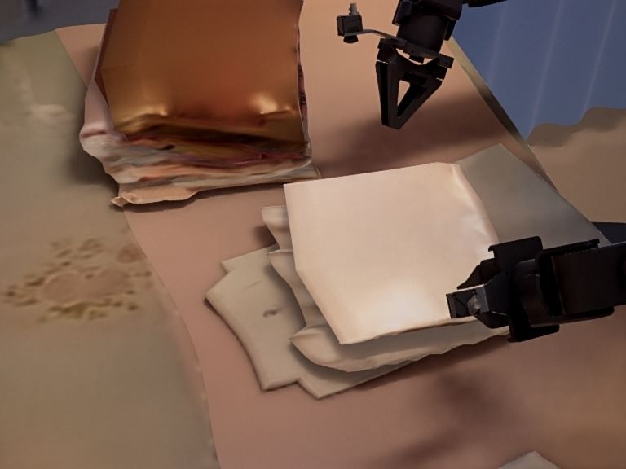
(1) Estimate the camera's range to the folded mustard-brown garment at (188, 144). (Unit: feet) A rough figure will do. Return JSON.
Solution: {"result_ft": 5}
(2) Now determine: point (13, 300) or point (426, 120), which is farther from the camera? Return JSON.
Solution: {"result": "point (426, 120)"}
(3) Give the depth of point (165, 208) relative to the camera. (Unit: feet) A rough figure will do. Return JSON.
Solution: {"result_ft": 5}
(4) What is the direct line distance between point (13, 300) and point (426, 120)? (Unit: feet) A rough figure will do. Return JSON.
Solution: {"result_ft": 2}
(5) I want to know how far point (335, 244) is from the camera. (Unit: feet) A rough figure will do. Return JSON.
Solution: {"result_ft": 5}
